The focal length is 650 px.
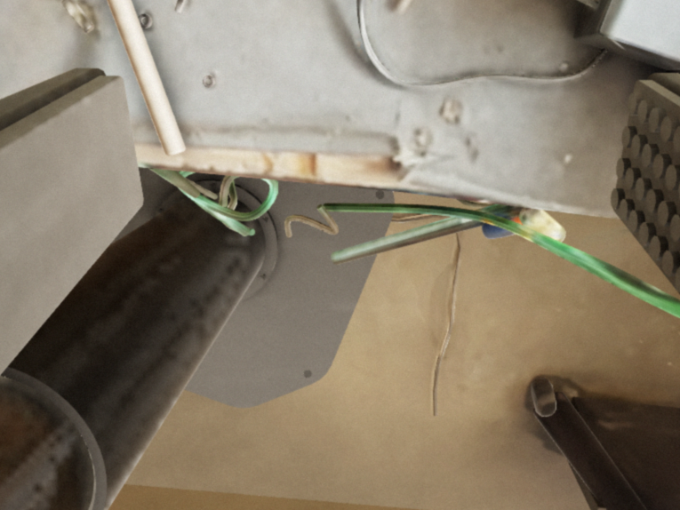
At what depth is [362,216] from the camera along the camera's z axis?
3.149 feet

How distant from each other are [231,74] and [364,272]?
0.736 meters

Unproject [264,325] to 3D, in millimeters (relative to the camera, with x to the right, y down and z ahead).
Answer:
(-117, 109, 1017)

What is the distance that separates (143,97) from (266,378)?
0.827 m

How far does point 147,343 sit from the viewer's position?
520 millimetres

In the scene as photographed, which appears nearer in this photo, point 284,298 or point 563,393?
point 284,298

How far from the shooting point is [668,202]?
3.06 inches

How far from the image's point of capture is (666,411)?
4.481 ft

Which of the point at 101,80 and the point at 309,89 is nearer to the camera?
the point at 101,80

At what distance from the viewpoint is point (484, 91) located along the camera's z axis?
254 millimetres

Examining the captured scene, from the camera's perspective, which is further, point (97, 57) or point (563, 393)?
point (563, 393)

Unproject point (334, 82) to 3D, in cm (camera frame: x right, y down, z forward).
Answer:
(-0.2, -6.9, 25.7)

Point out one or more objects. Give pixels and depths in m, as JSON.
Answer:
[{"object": "thin rod", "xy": [158, 99], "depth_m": 0.255}, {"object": "grey box", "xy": [653, 3], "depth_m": 0.215}]

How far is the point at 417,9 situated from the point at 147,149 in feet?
0.402

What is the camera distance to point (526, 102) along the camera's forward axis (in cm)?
25.4

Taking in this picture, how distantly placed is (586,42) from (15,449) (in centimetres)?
35.5

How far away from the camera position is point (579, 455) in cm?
128.4

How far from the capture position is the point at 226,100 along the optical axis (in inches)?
10.30
